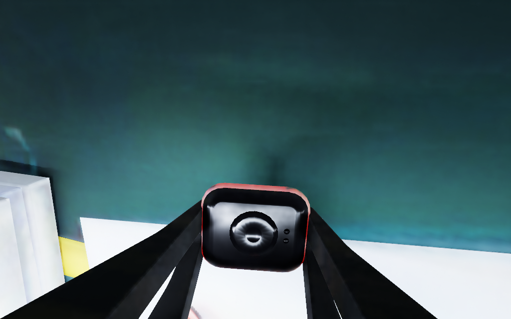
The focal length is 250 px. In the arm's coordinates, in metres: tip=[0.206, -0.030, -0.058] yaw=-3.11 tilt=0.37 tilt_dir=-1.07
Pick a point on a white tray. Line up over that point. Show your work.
White tray: pixel (40, 191)
Where the gripper would land: (268, 190)
Gap right in the image ≈ -0.159 m
Gap up in the image ≈ -0.019 m
Image right, in the arm's axes = (cos(yaw), sin(yaw)) = (cos(-3.11), sin(-3.11)) = (-1.000, -0.032)
Image up, in the arm's axes = (-sin(yaw), cos(yaw)) = (0.032, -1.000)
Move = gap right * image right + gap up * image up = -0.159 * (-1.000, -0.032) + (-0.019) * (0.032, -1.000) = (0.158, 0.024) m
Goal = tip + move = (0.206, -0.030) + (0.158, 0.024) = (0.364, -0.006) m
Distance to move = sqrt(0.158^2 + 0.024^2) = 0.160 m
Lined up already (within 0.02 m)? 0.160 >= 0.02, so no
